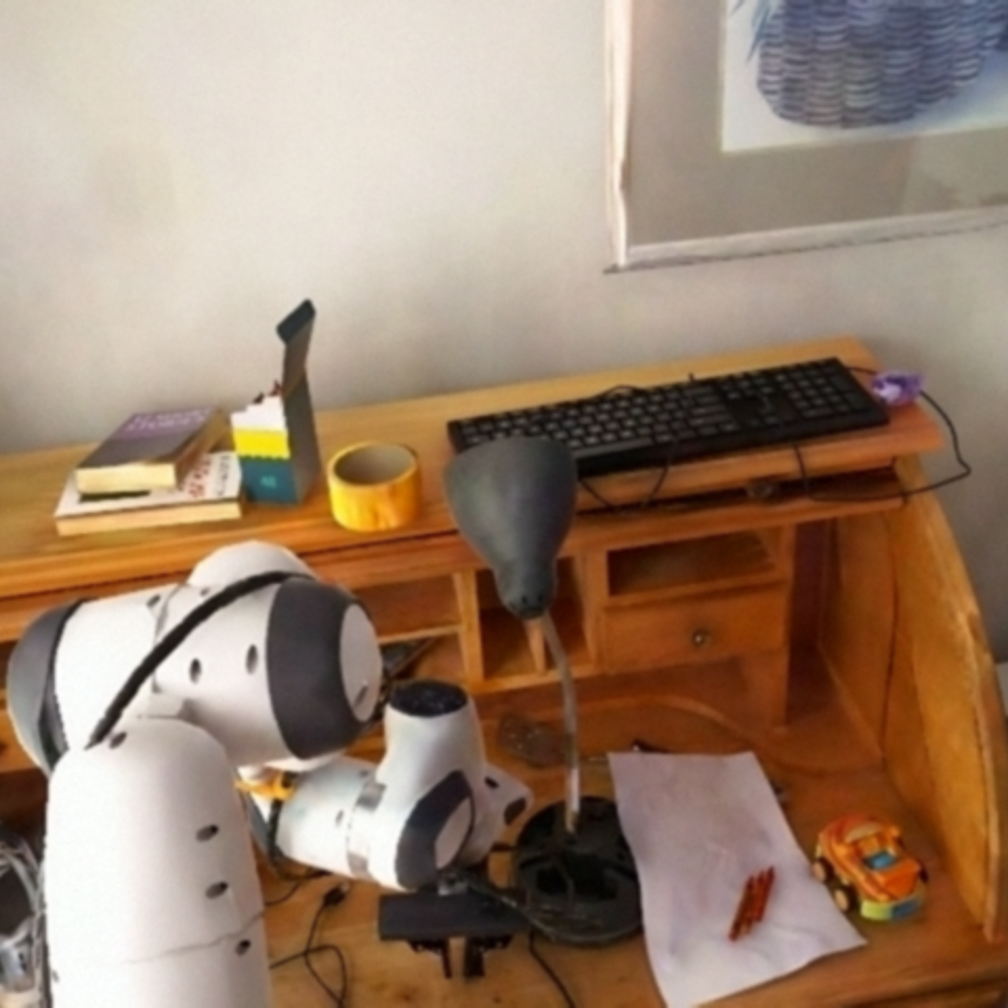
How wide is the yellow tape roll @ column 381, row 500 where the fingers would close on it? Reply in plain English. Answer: To grasp the yellow tape roll @ column 381, row 500, the gripper must open about 0.09 m.
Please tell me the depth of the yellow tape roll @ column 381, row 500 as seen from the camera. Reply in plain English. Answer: The camera is separated from the yellow tape roll @ column 381, row 500 by 1.28 m.
